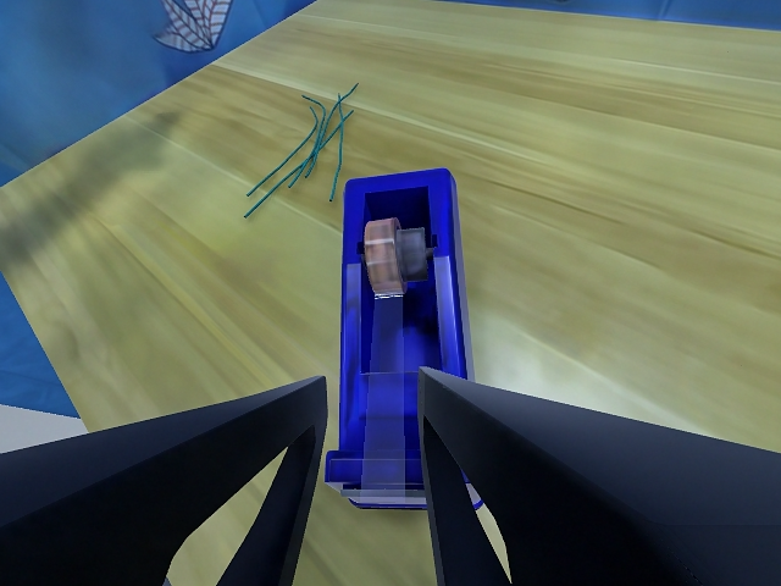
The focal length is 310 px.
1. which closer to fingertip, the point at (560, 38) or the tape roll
The tape roll
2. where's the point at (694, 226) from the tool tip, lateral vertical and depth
Right 19.4cm, up 4.4cm and forward 11.8cm
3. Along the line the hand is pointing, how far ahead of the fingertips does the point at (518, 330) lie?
Approx. 8.7cm
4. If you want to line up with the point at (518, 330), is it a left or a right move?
Right
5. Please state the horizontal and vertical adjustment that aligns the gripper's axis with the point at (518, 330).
Right 7.7cm and down 1.2cm
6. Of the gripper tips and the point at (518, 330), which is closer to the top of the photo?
The point at (518, 330)
